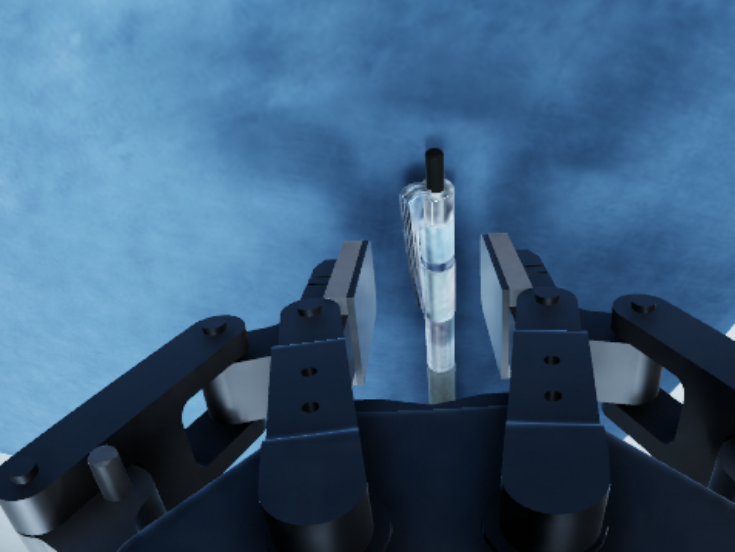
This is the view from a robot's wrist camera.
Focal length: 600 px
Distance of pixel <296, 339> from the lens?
about 107 mm
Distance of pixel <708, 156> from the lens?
about 145 mm
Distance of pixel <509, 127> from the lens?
about 144 mm
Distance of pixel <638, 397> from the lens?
about 107 mm
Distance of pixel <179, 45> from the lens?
about 130 mm
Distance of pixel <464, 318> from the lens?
about 199 mm
